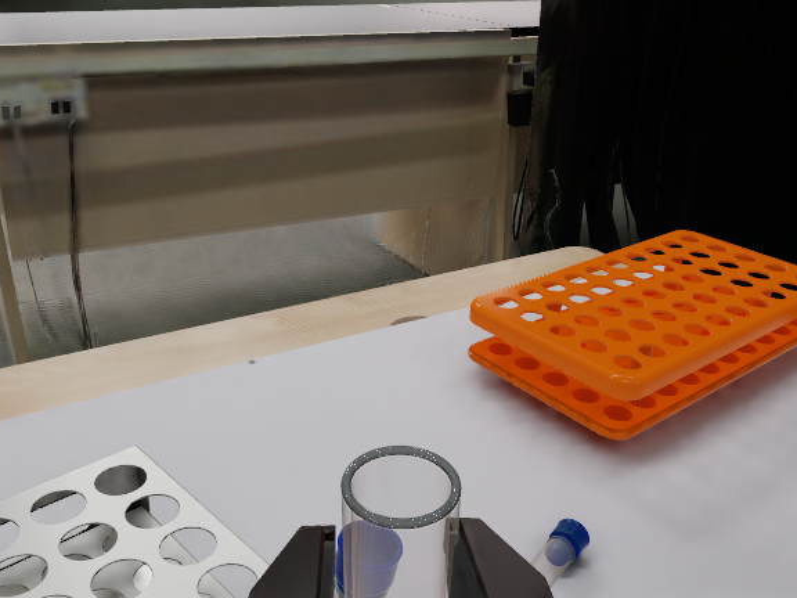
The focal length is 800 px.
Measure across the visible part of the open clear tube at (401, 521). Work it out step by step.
Physical size ≈ 1.4 cm
Edge pixels: (342, 521), (459, 521)
Size in the image = 459 − 342 = 117 px
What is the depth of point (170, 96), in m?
1.562
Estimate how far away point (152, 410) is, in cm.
46.9
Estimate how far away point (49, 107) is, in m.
1.465
